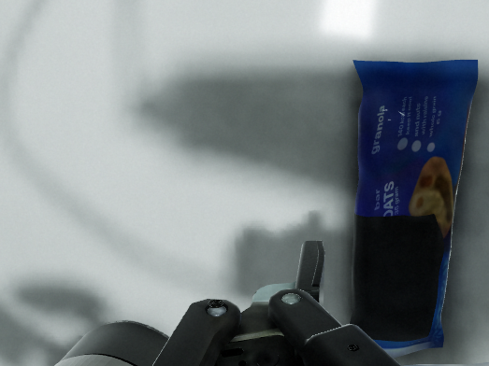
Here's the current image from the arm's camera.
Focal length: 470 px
* **Own-frame vertical gripper shift toward the blue packet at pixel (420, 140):** Up.
* **the spot at pixel (69, 311) left/right from fingers:** Left: 7.0 in.
* **the spot at pixel (208, 192) offset from fingertips:** Left: 3.4 in / up: 0.3 in / forward: 1.8 in.
* **side offset from the fingertips to the blue packet:** Right: 0.2 in.
* **wrist-cam vertical offset from the tool axis to the spot at pixel (69, 311):** Down: 2.4 in.
* **jaw tips to the blue packet forward along the approach axis:** 1.3 in.
